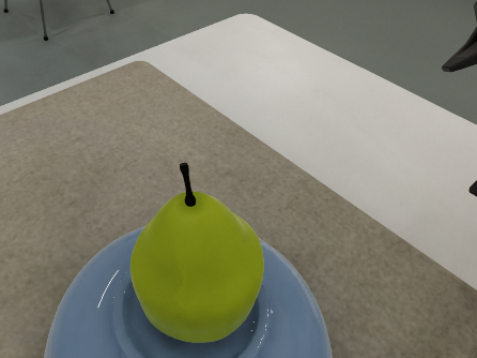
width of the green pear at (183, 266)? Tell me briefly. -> Just about 6.4 cm.
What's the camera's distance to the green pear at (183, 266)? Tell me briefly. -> 20.1 cm from the camera.
